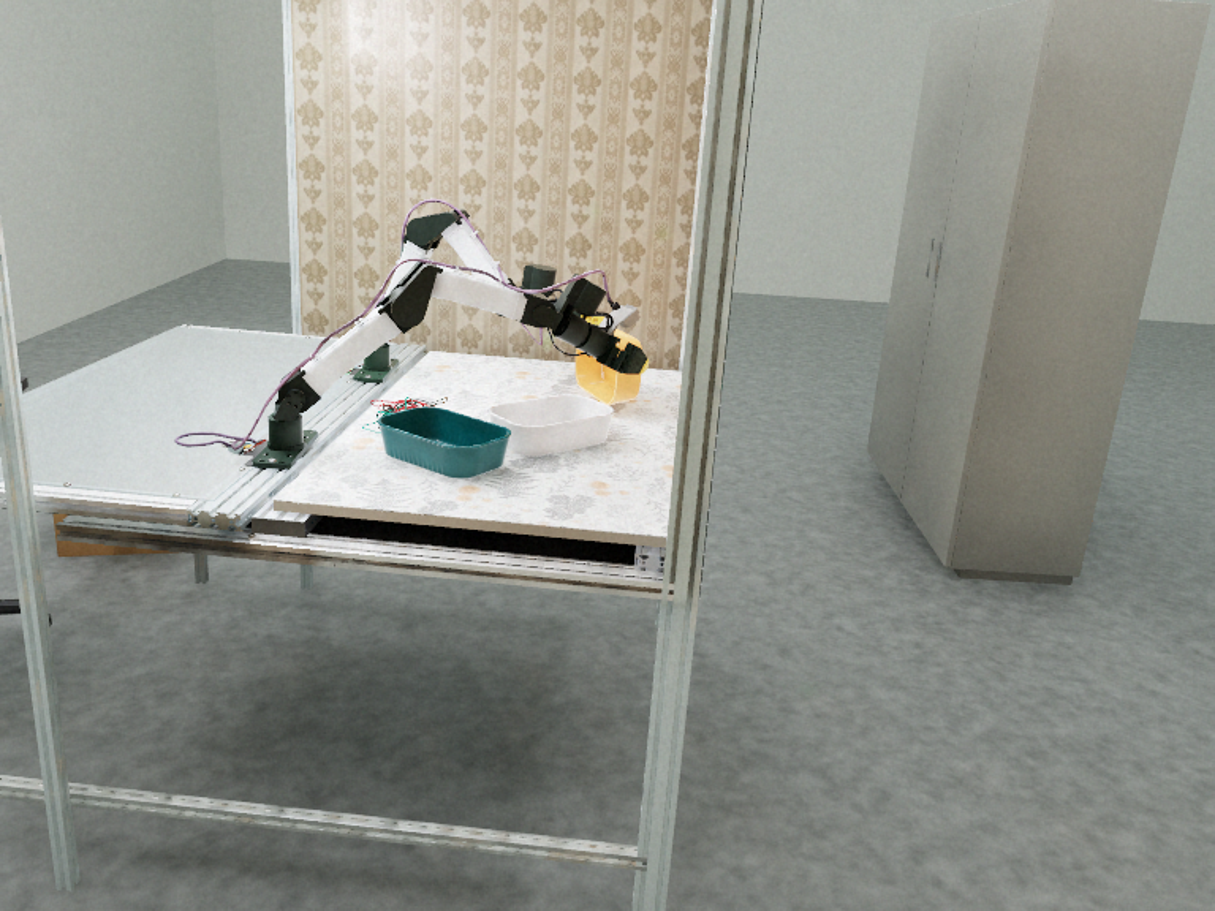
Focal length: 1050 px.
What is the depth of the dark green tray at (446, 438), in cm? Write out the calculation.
Real span ≈ 25.8 cm
Edges: (378, 422), (504, 460)
Span in the image = √((504 - 378)² + (460 - 422)²) = 132 px
Depth = focal length · real span / span in the image = 1050 · 25.8 / 132 = 205.2 cm
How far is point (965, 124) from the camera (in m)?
3.566
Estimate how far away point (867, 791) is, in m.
2.387
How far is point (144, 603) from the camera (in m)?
3.004
